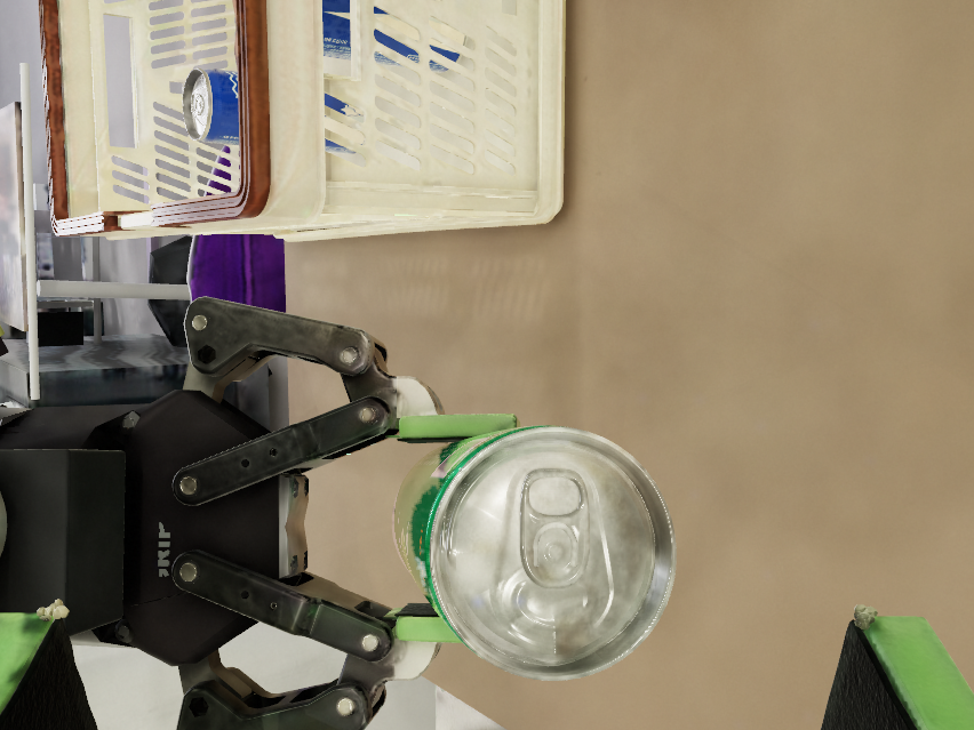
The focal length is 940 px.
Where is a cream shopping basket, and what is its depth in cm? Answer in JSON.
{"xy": [474, 171], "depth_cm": 54.3}
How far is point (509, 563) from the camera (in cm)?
18.9
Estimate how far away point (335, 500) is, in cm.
85.1
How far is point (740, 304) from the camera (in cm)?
47.8
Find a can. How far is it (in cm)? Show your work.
Pixel: (585, 590)
Endpoints: (468, 438), (624, 657)
Apparent size = √((624 - 468)² + (657 - 438)²) = 269 px
Physical size ≈ 5.7 cm
Distance from the camera = focal length · physical size / apparent size = 940 · 5.7 / 269 = 19.9 cm
